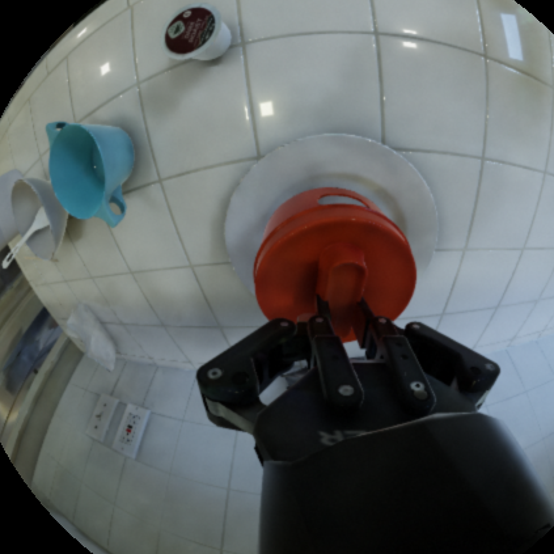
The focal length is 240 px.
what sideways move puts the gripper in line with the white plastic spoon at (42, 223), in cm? Left by 41.4 centimetres.
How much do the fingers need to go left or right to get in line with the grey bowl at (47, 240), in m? Left by 0.414 metres.
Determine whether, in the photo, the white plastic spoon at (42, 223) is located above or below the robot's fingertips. Above.
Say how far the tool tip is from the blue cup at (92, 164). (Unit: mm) 310 millimetres.
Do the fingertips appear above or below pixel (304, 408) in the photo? Above.
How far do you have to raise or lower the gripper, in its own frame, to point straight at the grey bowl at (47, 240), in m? Up by 0.065 metres.
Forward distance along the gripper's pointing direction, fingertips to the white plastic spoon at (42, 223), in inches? 2.4 inches.
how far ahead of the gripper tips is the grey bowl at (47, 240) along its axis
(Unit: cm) 6.6 centimetres.
